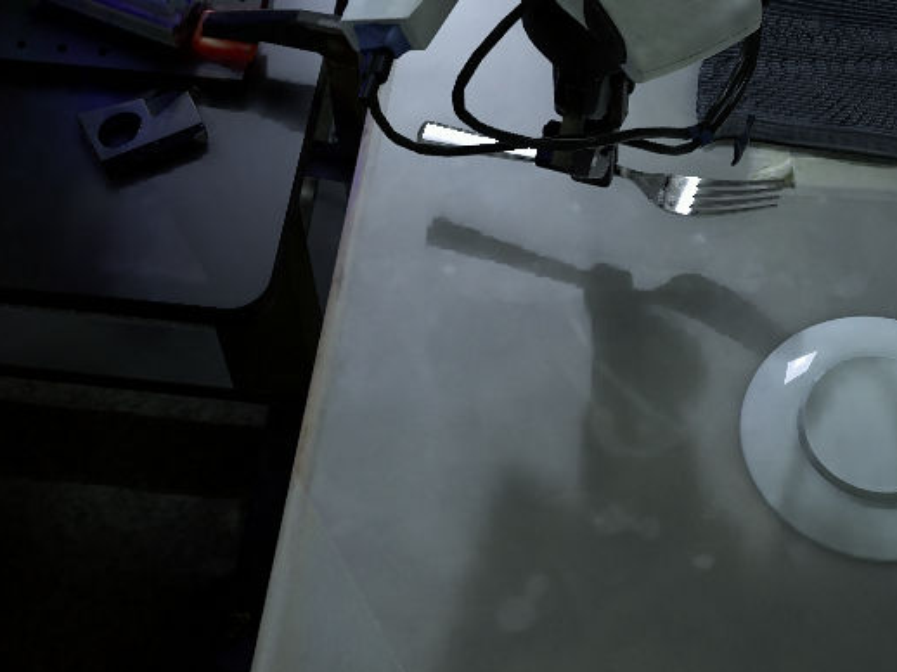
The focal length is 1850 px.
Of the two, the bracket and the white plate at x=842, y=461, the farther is the bracket.
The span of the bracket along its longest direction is 0.064 meters.
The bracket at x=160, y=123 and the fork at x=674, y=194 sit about 0.308 meters from each other.
